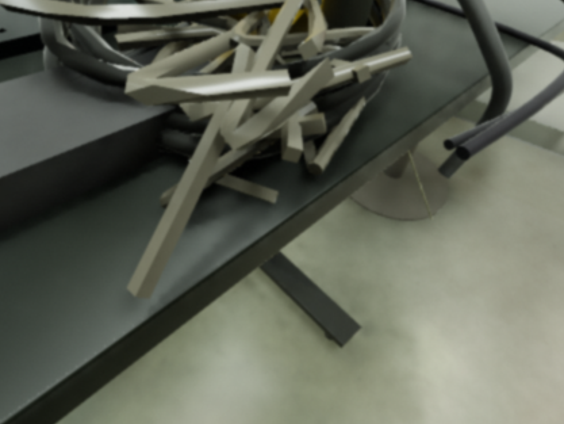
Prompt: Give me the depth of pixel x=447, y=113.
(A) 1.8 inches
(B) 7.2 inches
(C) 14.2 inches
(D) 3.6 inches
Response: B

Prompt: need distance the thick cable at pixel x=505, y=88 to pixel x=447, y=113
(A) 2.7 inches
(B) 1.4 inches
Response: B

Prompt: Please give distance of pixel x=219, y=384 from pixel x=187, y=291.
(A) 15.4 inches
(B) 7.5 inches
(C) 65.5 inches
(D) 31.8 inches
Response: D

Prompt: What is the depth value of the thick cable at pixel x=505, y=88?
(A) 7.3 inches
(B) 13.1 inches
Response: A

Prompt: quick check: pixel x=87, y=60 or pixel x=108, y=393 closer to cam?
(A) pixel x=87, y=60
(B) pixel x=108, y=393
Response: A

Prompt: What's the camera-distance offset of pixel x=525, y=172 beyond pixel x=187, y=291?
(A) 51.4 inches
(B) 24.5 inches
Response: A

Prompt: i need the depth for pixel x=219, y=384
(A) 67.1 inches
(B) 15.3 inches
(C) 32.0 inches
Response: C

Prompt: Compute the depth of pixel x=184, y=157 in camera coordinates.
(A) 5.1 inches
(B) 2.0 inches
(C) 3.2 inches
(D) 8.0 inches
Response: A

